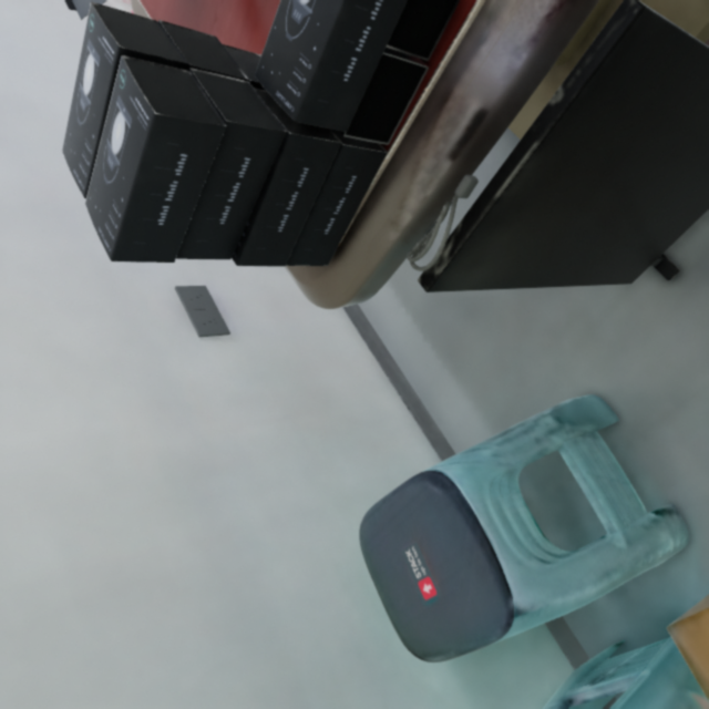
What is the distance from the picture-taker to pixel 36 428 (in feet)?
3.921

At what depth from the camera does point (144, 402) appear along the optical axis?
1.354 m

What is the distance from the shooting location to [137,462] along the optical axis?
1.253 meters

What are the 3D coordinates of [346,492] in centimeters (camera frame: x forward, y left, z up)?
(146.6, 2.0, -32.4)

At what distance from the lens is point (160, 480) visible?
4.107 ft

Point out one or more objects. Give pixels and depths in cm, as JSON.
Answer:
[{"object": "grey rectangular plate", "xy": [202, 320], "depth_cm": 159.0}]

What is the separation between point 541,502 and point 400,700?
0.599m

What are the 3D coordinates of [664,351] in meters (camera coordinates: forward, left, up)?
(1.305, -0.648, 0.006)

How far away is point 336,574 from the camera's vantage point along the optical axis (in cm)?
131.0

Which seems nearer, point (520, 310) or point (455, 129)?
point (455, 129)

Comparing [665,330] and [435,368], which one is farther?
[435,368]

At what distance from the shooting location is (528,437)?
4.010ft

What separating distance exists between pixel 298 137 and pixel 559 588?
835 mm

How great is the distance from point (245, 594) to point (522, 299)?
0.931m

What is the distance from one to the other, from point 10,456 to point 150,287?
1.922 ft

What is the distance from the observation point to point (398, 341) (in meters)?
1.870

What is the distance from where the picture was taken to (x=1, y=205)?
1522mm

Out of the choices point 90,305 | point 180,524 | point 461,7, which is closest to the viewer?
point 461,7
